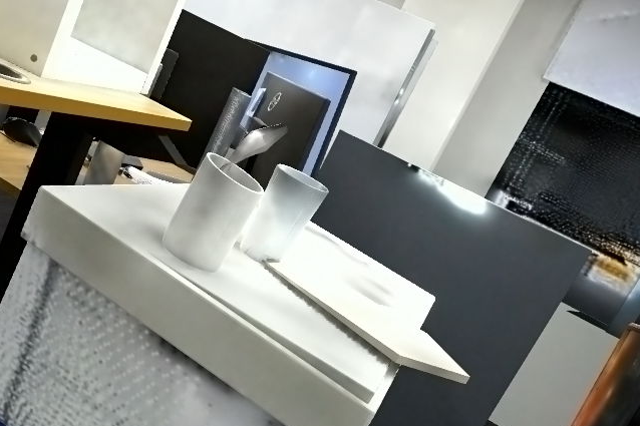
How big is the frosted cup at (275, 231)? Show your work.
Actual size ~ 10.9 cm
Endpoints: (260, 263), (304, 174)
Apparent size = sqrt((304 - 260)**2 + (263 - 174)**2) = 99 px
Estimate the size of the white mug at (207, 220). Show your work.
Actual size ~ 10.1 cm
Endpoints: (184, 262), (238, 167)
Apparent size = sqrt((238 - 184)**2 + (262 - 167)**2) = 109 px
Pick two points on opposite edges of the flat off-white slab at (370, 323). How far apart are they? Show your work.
Actual size ~ 22.1 cm
Endpoints: (265, 260), (467, 381)
Apparent size = sqrt((467 - 265)**2 + (381 - 260)**2) = 235 px
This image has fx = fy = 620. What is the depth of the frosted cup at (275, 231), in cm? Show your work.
Distance from the camera = focal length * actual size / apparent size = 620 * 10.9 / 99 = 68.3 cm
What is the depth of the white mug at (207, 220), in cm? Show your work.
Distance from the camera = focal length * actual size / apparent size = 620 * 10.1 / 109 = 57.4 cm
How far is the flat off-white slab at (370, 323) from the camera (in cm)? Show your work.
Distance from the camera = focal length * actual size / apparent size = 620 * 22.1 / 235 = 58.3 cm
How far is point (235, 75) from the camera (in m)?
1.522
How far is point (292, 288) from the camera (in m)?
0.625
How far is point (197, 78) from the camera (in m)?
1.503
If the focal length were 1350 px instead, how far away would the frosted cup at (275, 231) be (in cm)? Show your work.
Distance from the camera = focal length * actual size / apparent size = 1350 * 10.9 / 99 = 148.6 cm
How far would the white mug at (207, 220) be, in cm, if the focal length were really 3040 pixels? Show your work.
Distance from the camera = focal length * actual size / apparent size = 3040 * 10.1 / 109 = 281.7 cm
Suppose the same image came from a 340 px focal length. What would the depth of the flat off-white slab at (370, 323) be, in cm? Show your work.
Distance from the camera = focal length * actual size / apparent size = 340 * 22.1 / 235 = 32.0 cm
